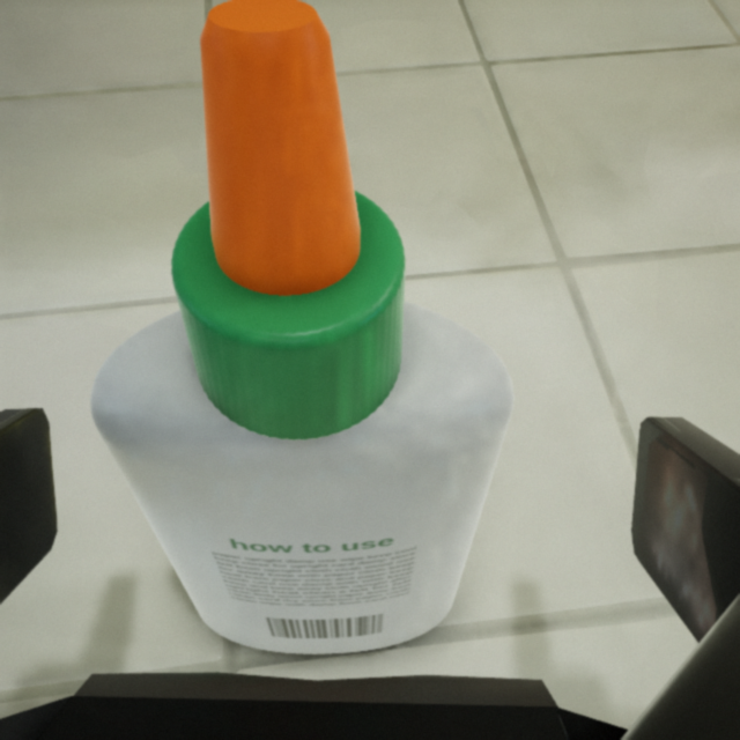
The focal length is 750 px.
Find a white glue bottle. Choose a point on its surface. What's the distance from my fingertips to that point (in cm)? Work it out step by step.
Where the fingertips would meet: pixel (347, 444), depth ≈ 12.4 cm
White glue bottle: pixel (266, 489), depth ≈ 10.2 cm
Ahead = object depth − fingertip depth = 10.2 − 12.4 = -2.2 cm
Right of the fingertips ≈ -1.0 cm
Down from the fingertips ≈ 0.4 cm
Total distance = √(ahead² + right² + down²) = √((-2.2)² + (-1.0)² + 0.4²) = 2.4 cm
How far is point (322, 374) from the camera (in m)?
0.08
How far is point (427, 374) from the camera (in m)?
0.10
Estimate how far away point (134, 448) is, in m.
0.10
